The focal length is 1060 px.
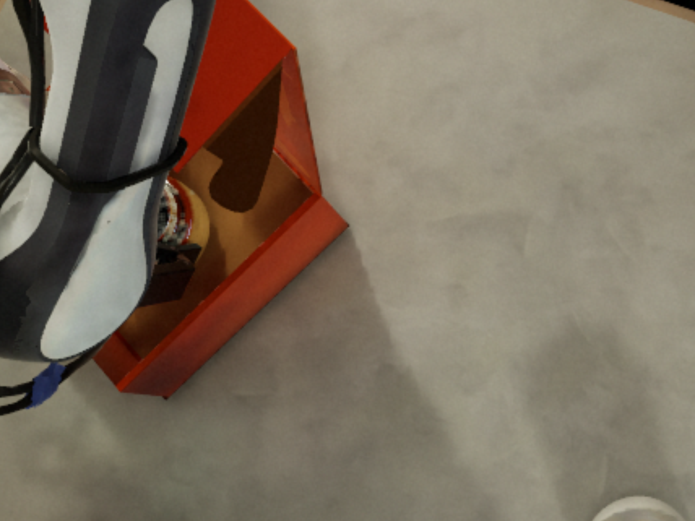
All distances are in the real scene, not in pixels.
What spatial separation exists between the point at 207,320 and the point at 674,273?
34.6 cm

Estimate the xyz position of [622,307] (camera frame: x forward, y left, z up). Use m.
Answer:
(0.782, -0.205, -0.035)

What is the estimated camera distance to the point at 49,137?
1.477ft

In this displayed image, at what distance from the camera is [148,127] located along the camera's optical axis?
0.46 meters

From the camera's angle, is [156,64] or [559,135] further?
[559,135]

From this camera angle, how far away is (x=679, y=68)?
807 mm

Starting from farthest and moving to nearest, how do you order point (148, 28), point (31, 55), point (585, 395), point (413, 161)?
point (413, 161), point (585, 395), point (31, 55), point (148, 28)

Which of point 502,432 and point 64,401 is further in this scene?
point 64,401

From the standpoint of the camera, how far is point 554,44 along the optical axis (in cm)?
83.1

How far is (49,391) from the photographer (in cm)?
61.5

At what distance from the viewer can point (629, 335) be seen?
2.551 feet

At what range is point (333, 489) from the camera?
80.2cm

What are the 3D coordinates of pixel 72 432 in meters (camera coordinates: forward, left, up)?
(0.853, 0.217, -0.136)

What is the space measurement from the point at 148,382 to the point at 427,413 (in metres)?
0.21

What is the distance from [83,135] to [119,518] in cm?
47.1

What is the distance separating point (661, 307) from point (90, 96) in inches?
19.45

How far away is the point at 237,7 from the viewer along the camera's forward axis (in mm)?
566

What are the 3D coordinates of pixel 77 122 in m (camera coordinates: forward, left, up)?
(0.437, 0.109, 0.056)

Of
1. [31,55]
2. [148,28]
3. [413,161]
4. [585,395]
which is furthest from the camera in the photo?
[413,161]

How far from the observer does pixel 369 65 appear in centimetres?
85.9

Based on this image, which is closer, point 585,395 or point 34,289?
point 34,289

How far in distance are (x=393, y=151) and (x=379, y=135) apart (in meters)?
0.02

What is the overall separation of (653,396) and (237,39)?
16.09 inches
